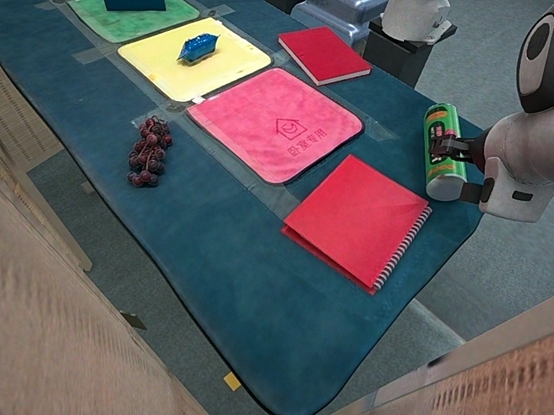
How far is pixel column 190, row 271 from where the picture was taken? 0.535 m.
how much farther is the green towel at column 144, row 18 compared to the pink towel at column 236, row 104 0.185 m.
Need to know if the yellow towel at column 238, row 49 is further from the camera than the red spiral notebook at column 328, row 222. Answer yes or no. Yes.
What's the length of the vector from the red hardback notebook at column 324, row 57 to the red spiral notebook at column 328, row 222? 0.502 m.
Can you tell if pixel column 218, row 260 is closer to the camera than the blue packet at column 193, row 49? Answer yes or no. Yes.
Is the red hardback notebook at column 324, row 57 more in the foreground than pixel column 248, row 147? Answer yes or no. No.
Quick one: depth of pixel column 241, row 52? 0.895 m.
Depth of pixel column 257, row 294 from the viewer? 0.522 m.
